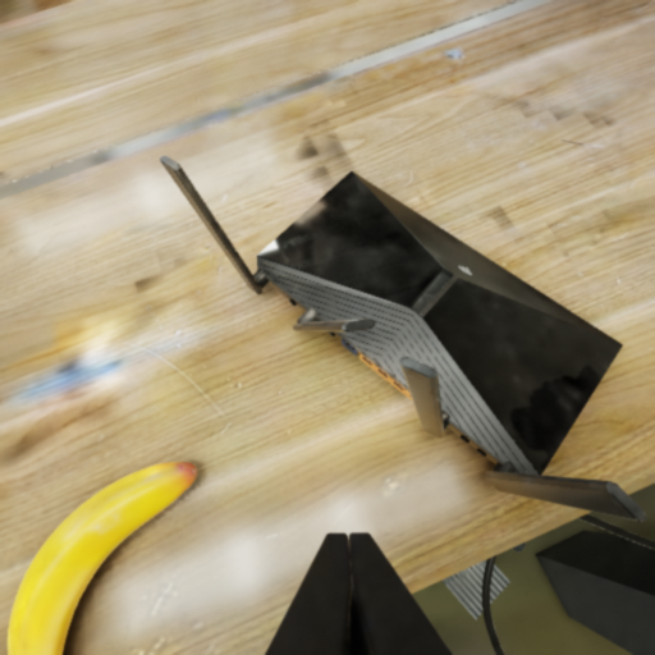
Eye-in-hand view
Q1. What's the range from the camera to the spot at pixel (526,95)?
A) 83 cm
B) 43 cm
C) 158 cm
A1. B

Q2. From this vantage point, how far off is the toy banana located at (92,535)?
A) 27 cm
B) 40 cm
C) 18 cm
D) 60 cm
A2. A

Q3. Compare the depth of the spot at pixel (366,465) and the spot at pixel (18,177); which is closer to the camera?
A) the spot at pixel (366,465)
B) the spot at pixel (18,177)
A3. A

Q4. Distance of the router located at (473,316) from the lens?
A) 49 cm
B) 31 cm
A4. B

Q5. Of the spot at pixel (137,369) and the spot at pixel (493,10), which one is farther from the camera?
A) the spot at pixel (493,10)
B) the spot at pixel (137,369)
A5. A

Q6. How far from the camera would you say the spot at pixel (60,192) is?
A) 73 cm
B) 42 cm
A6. B

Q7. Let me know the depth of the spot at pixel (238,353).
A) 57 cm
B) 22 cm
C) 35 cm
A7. C

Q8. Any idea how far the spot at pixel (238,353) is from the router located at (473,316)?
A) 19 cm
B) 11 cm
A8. A

